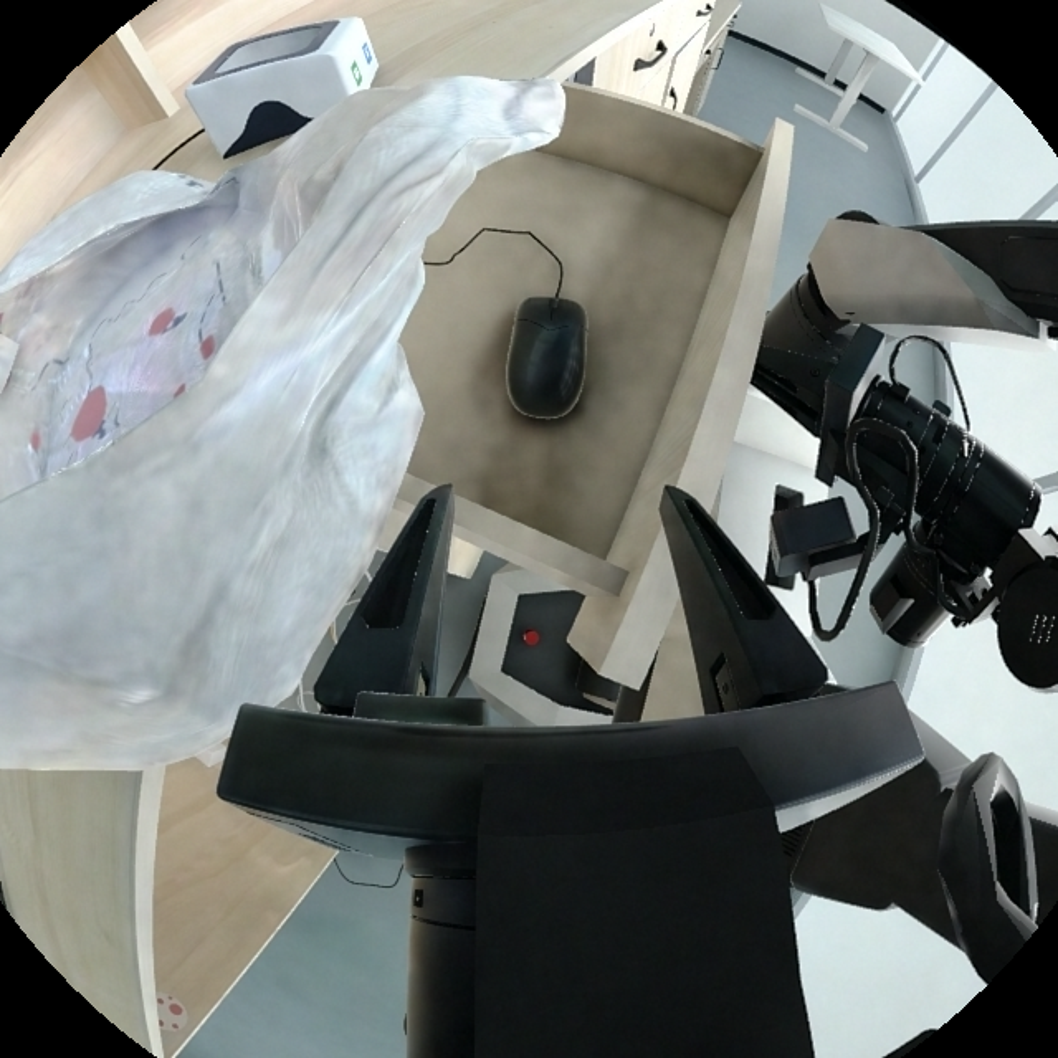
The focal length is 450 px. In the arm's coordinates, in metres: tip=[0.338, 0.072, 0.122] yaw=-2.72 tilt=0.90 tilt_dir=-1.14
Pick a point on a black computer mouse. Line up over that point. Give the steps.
Black computer mouse: pixel (539, 323)
Spot straight below the gripper: (549, 537)
Offset right in the picture ≈ -0.001 m
Offset up in the picture ≈ 0.149 m
Picture right, in the arm's axes = (cos(yaw), sin(yaw)) = (cos(-2.72), sin(-2.72)) = (-0.912, -0.409)
Picture up, in the arm's axes = (-sin(yaw), cos(yaw)) = (0.409, -0.912)
Move = offset right × picture right + offset up × picture up = -0.001 × (-0.912, -0.409) + 0.149 × (0.409, -0.912) = (0.062, -0.135) m
New position = tip + move = (0.338, 0.072) + (0.062, -0.135) = (0.400, -0.063) m
Length of the move = √(0.062² + (-0.135)²) = 0.149 m
Lined up to begin with (within 0.02 m)? 0.149 ≥ 0.02, so no
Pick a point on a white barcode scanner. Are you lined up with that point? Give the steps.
White barcode scanner: pixel (250, 118)
Spot straight below the gripper: (549, 537)
Offset right in the picture ≈ -0.191 m
Offset up in the picture ≈ 0.264 m
Picture right, in the arm's axes = (cos(yaw), sin(yaw)) = (cos(-2.72), sin(-2.72)) = (-0.912, -0.409)
Picture up, in the arm's axes = (-sin(yaw), cos(yaw)) = (0.409, -0.912)
Move = offset right × picture right + offset up × picture up = -0.191 × (-0.912, -0.409) + 0.264 × (0.409, -0.912) = (0.282, -0.163) m
New position = tip + move = (0.338, 0.072) + (0.282, -0.163) = (0.620, -0.091) m
Length of the move = √(0.282² + (-0.163)²) = 0.326 m
Lined up (within 0.02 m)? 0.326 ≥ 0.02, so no
